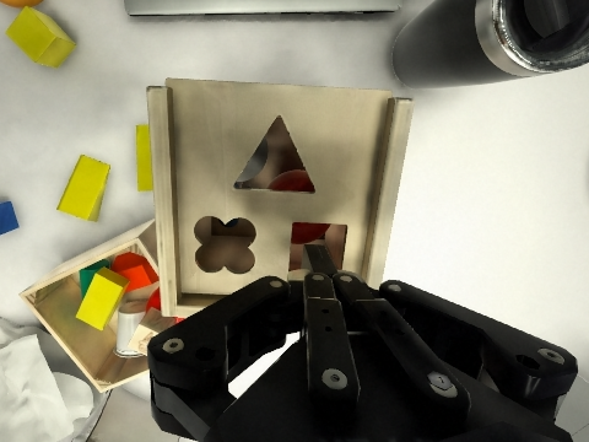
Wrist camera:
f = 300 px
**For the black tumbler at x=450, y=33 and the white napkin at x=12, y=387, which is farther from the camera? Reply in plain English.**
The white napkin is more distant.

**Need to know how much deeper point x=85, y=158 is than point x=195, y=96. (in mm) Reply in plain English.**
122mm more distance.

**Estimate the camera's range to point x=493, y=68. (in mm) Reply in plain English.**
It's roughly 180mm from the lens.

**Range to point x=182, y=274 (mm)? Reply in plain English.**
It's about 195mm away.

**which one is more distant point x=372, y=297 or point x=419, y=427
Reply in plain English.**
Point x=372, y=297 is the farther one.

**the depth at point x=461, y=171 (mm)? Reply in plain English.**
I'd say 329mm.

